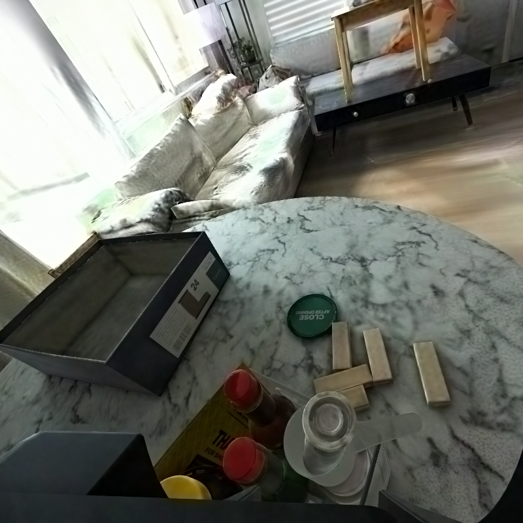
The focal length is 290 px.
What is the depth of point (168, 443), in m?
0.40
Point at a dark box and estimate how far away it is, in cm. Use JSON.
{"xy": [131, 289], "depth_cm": 68.2}
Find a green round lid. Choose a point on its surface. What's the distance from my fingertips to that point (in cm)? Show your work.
Where the fingertips would meet: at (319, 496), depth ≈ 13.1 cm
Green round lid: at (308, 315), depth ≈ 47.8 cm
Forward = object depth - fingertip depth = 47.8 - 13.1 = 34.7 cm
Right of the fingertips ≈ 0.3 cm
Down from the fingertips ≈ -1.8 cm
Distance = √(forward² + right² + down²) = √(34.7² + 0.3² + (-1.8)²) = 34.7 cm
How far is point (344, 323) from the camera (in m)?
0.43
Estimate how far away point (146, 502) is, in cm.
3.5
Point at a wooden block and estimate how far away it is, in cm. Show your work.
Location: (354, 376)
Opposite edges: (315, 391), (371, 374)
Size in pixels = √((371 - 315)² + (391 - 374)²) = 59 px
Actual size ≈ 7.5 cm
Depth = focal length × actual size / size in pixels = 290 × 7.5 / 59 = 36.9 cm
